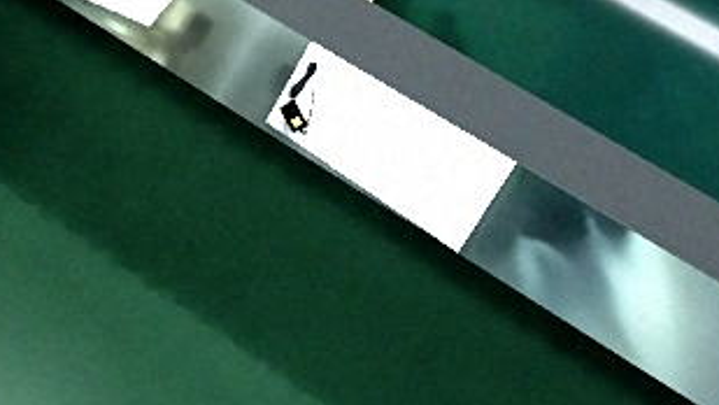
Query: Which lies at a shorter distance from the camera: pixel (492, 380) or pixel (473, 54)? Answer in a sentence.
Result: The nearer one is pixel (473, 54).
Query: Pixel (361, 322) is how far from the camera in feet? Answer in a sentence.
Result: It's 10.4 ft away.
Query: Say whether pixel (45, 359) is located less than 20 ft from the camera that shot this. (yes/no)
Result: yes
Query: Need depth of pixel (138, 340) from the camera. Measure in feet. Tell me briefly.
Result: About 10.7 ft from the camera.
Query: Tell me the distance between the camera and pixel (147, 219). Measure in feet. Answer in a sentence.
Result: It's about 10.8 ft away.
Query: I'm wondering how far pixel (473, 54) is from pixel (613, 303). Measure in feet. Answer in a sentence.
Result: I'd say 2.1 ft.
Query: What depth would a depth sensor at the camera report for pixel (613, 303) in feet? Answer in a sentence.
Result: The camera is 7.6 ft from pixel (613, 303).
